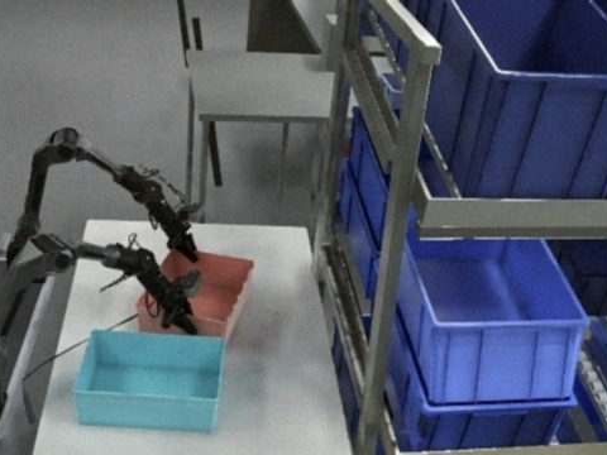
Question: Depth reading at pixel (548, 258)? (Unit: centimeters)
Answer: 214 centimeters.

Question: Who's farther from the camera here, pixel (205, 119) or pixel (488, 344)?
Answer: Pixel (205, 119).

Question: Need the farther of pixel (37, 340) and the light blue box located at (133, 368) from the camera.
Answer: Pixel (37, 340).

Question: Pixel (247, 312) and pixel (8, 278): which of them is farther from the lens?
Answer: Pixel (247, 312).

